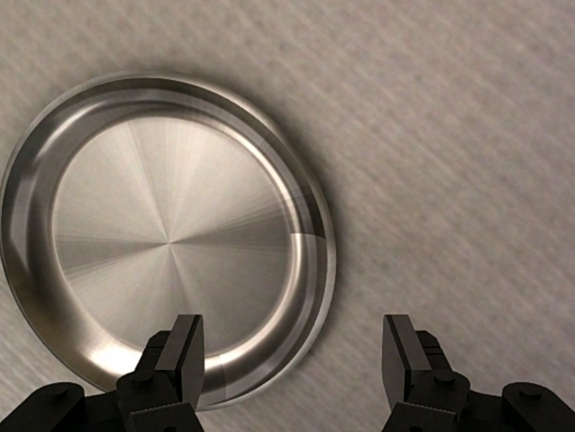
Would the point at (25, 289) be more than 20 inches from the camera in this shot? Return a boolean.
False
Estimate the distance from the camera to the round silver container @ (112, 212). Give it in inches.
Roughly 11.0 inches.
What distance separates the point at (345, 177) from the camera in inches?
Roughly 10.1 inches.
What depth does the camera see the point at (352, 342) at in inches?
Roughly 10.8 inches.
What is the distance between the camera and the point at (53, 329) in inches?
Roughly 11.4 inches.
From this vantage point, how far off is the point at (281, 418) in inches?
Roughly 11.4 inches.
Estimate the real-world distance between the point at (294, 304) and the round silver container @ (112, 212). Give it in inches.
Roughly 3.3 inches.
